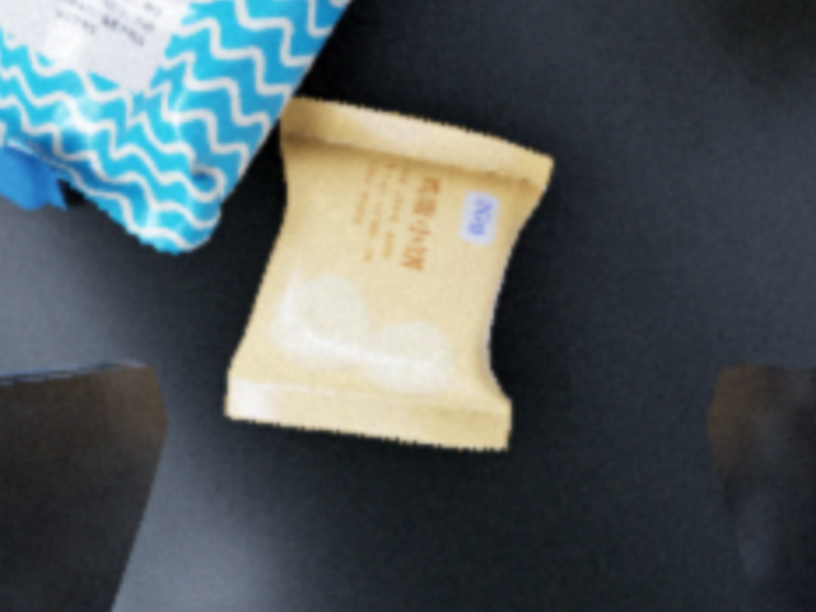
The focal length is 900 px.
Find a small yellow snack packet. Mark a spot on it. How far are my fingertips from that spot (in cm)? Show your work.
Where the fingertips would meet: at (435, 397), depth ≈ 11.2 cm
Small yellow snack packet: at (337, 323), depth ≈ 19.4 cm
Ahead = object depth - fingertip depth = 19.4 - 11.2 = 8.2 cm
Right of the fingertips ≈ -2.3 cm
Down from the fingertips ≈ -0.1 cm
Distance = √(ahead² + right² + down²) = √(8.2² + (-2.3)² + (-0.1)²) = 8.5 cm
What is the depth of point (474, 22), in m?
0.230
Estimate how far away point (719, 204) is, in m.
0.229
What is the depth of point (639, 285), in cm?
22.6
